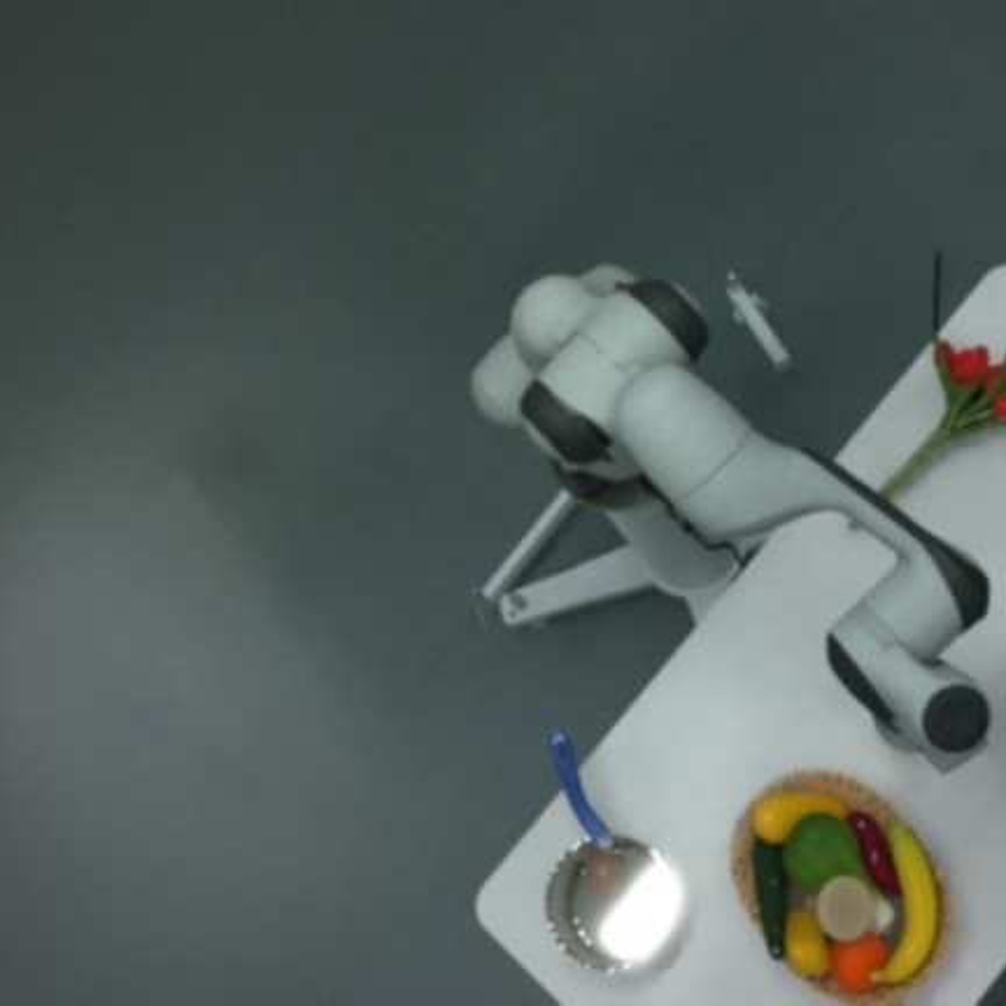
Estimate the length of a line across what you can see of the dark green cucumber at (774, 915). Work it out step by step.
Physical size ≈ 15.1 cm
Endpoints: (766, 840), (780, 958)
Size in pixels = √((780 - 766)² + (958 - 840)²) = 119 px
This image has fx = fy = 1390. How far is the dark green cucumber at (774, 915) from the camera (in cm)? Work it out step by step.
Depth = focal length · physical size / size in pixels = 1390 · 15.1 / 119 = 176.4 cm
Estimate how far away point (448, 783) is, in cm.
273.4
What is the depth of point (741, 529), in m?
1.36
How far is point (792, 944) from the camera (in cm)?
171.9
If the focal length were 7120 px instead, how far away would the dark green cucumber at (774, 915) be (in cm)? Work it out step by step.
Depth = focal length · physical size / size in pixels = 7120 · 15.1 / 119 = 903.5 cm
